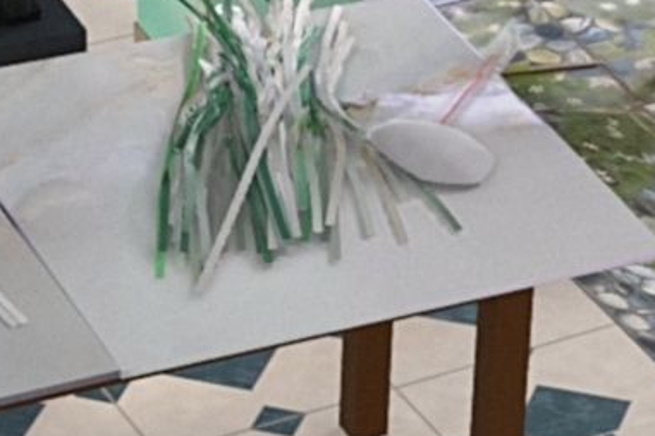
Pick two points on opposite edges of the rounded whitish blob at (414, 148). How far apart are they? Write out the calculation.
Physical size ≈ 13.5 cm
Opposite edges: (369, 141), (493, 162)
Size in the image = √((493 − 369)² + (162 − 141)²) = 126 px
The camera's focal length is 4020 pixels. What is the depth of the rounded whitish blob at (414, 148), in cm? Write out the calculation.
Distance from the camera = focal length × physical size / size in the image = 4020 × 13.5 / 126 = 430.7 cm
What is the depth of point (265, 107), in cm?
433.5
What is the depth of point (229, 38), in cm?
451.7
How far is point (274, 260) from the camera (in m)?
4.15
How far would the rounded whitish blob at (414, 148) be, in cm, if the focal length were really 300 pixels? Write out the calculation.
Distance from the camera = focal length × physical size / size in the image = 300 × 13.5 / 126 = 32.1 cm
